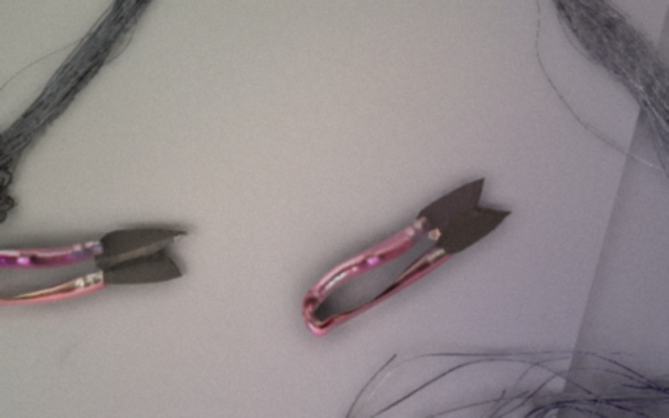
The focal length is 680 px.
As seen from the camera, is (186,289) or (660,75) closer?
(186,289)

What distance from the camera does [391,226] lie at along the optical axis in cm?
30.4

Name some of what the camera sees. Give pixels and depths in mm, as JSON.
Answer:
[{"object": "pink thread snips", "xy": [119, 263], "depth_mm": 290}]

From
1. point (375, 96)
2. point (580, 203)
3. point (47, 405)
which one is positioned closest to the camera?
point (47, 405)

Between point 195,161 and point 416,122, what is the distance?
0.107 meters

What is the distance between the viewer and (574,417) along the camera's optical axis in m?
0.278

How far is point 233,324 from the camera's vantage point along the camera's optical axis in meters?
0.285

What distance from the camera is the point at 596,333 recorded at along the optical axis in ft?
0.963

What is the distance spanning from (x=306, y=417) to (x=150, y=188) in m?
0.126

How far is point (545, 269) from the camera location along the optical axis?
294 mm

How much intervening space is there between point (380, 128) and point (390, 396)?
12.6 cm

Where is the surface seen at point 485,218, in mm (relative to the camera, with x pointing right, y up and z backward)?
(66, -4, -299)

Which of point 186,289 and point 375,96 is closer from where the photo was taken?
point 186,289

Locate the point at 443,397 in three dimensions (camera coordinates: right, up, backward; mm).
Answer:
(43, -75, -271)

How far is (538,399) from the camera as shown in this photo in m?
0.267

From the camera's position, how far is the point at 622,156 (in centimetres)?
31.9

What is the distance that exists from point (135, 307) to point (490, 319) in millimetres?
150

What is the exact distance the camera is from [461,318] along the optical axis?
28.5 cm
